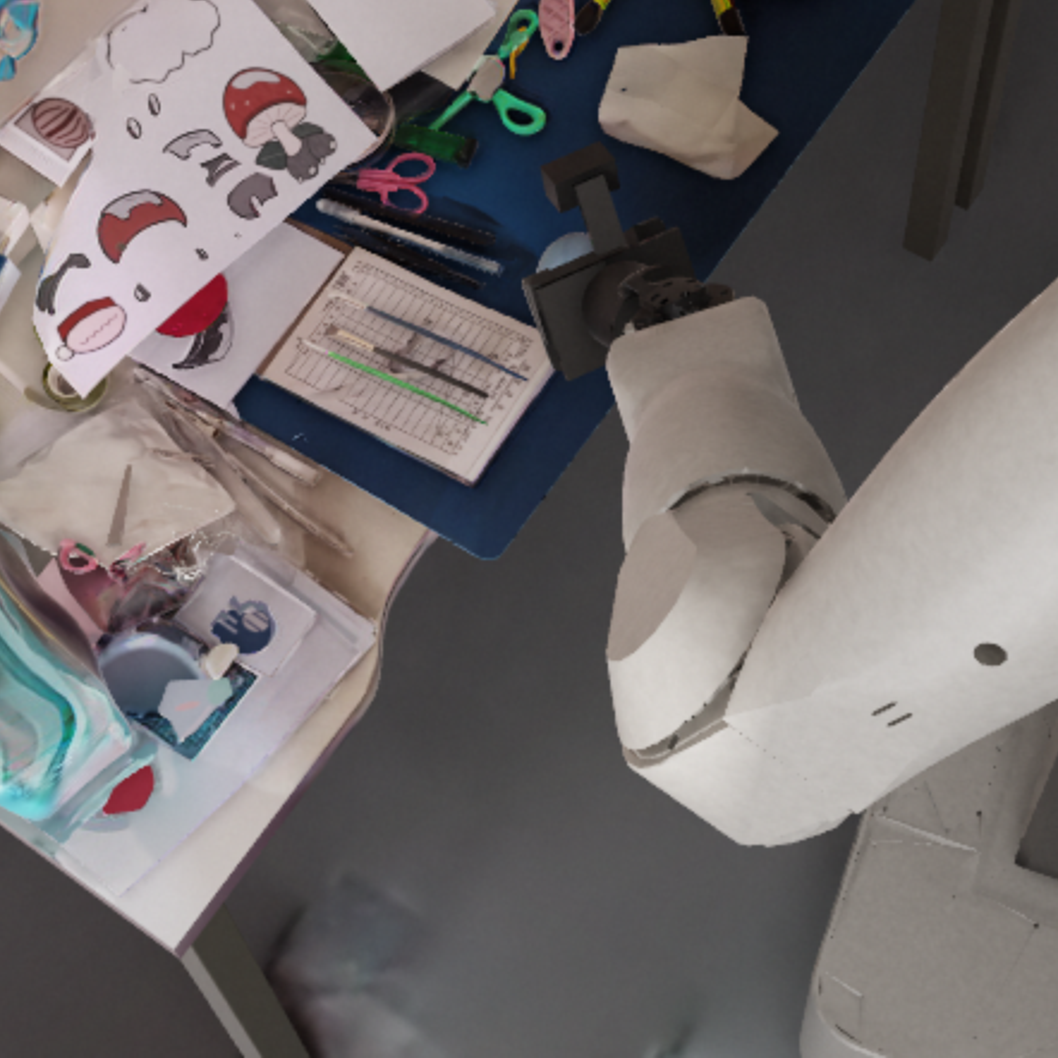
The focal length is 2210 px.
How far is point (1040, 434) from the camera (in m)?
0.704
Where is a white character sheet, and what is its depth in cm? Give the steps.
Pixel: (149, 245)
Endpoints: (43, 261), (290, 45)
Size in the image = √((290 − 43)² + (261 − 45)²) = 328 px
True size ≈ 24.3 cm
Distance = focal length × true size ÷ size in the image = 2210 × 24.3 ÷ 328 = 163.7 cm
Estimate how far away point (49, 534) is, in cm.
145.6
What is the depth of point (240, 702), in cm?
142.1
